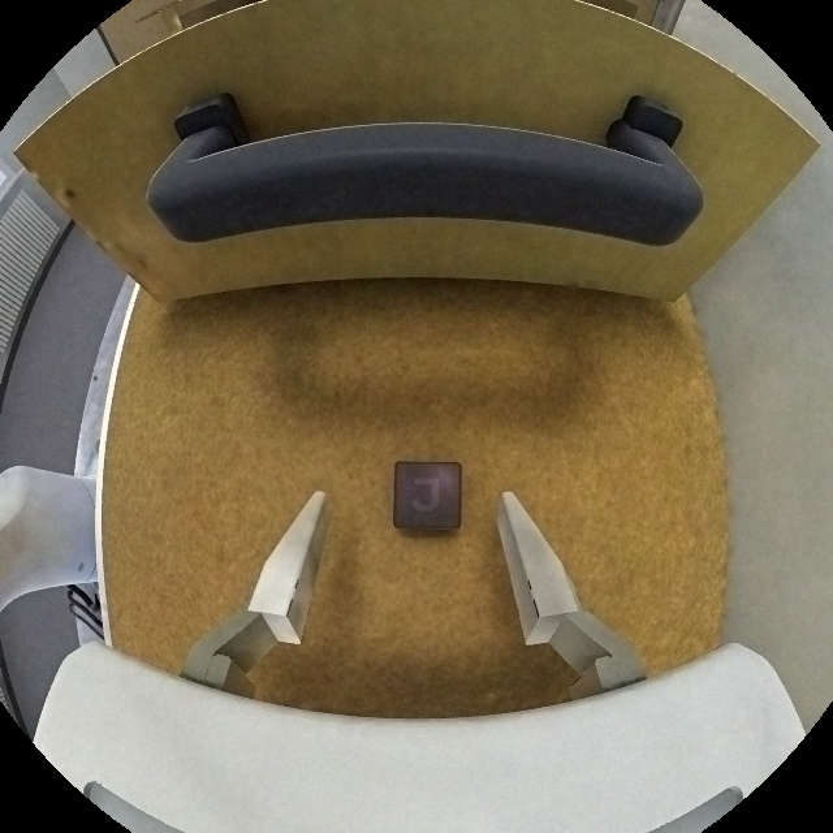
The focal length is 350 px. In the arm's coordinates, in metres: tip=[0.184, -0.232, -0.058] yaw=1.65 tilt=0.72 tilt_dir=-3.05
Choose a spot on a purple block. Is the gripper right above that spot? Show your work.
Purple block: pixel (439, 482)
Spot straight below the gripper: (414, 507)
Gap right in the image ≈ 0.011 m
Gap up in the image ≈ 0.011 m
Image right, in the arm's axes = (cos(yaw), sin(yaw)) = (cos(1.65), sin(1.65)) = (-0.079, 0.997)
Image up, in the arm's axes = (-sin(yaw), cos(yaw)) = (-0.997, -0.079)
Move = gap right × image right + gap up × image up = 0.011 × (-0.079, 0.997) + 0.011 × (-0.997, -0.079) = (-0.012, 0.010) m
Target = tip + move = (0.184, -0.232) + (-0.012, 0.010) = (0.172, -0.222) m
Distance to move = √((-0.012)² + 0.010²) = 0.016 m
Lined up (within 0.02 m)? 0.016 < 0.02, so yes
